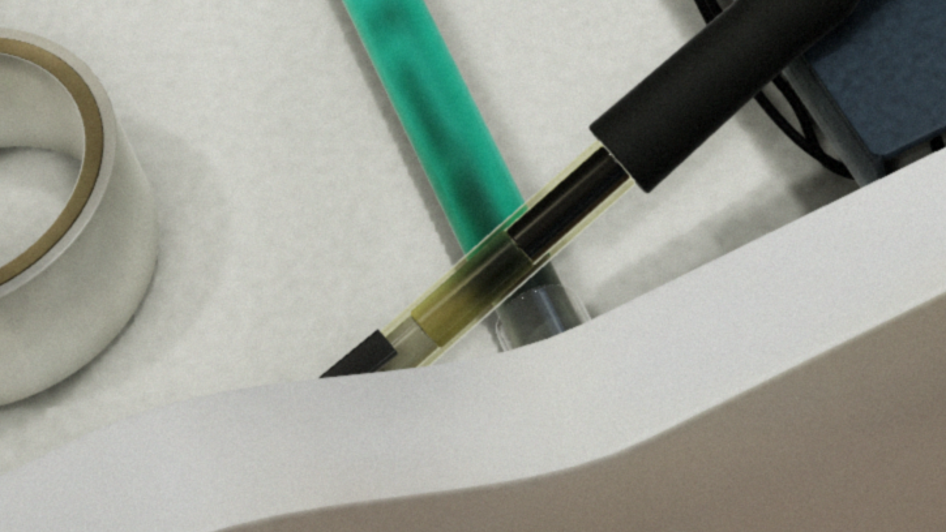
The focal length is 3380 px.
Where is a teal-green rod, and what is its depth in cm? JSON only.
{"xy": [470, 174], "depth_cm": 44.5}
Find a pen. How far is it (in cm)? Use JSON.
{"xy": [754, 42], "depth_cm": 42.1}
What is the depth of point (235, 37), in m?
0.482
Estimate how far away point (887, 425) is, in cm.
36.1
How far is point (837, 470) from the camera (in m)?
0.362
